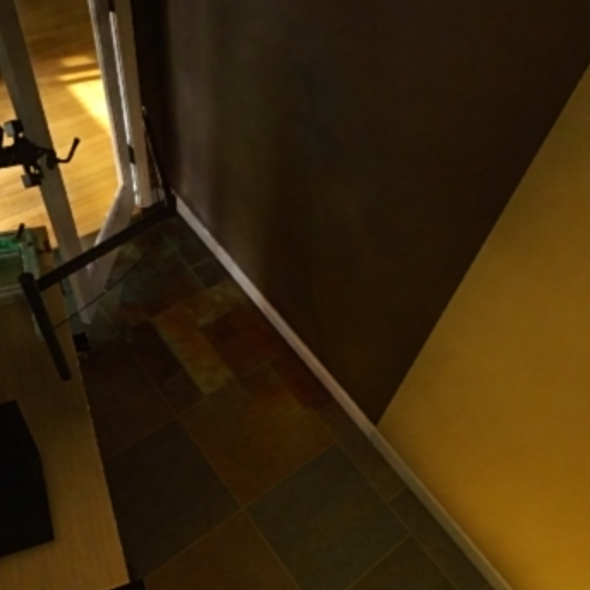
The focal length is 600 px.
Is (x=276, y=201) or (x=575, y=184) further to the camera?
(x=276, y=201)

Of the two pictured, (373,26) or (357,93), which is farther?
(357,93)

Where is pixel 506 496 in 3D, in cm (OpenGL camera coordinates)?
(70.0, -66.6, -192.8)

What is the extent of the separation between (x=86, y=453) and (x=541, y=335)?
4.060ft

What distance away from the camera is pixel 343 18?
157.8cm

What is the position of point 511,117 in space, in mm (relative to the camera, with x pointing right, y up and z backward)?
(466, 377, -1296)

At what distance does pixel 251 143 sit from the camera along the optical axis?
7.388 feet

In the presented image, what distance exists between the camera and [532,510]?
1.85 m

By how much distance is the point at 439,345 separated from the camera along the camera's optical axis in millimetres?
1861

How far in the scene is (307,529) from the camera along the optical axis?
2.30 meters

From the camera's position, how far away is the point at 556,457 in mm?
1648

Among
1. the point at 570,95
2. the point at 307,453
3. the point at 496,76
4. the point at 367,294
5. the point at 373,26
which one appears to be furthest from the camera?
the point at 307,453

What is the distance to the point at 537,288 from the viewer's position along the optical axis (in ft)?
4.73

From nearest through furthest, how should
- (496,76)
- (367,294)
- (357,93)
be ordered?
(496,76) < (357,93) < (367,294)

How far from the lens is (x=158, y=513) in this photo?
2.27 m

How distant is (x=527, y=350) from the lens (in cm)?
156.0

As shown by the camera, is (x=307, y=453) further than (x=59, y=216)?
Yes

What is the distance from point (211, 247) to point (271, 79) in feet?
3.90

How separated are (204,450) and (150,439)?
0.23m

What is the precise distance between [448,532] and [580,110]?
69.33 inches

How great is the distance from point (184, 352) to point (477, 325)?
1437mm

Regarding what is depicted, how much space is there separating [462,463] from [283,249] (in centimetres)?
105.9

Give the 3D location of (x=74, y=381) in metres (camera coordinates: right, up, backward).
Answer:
(-0.634, -0.254, -1.747)
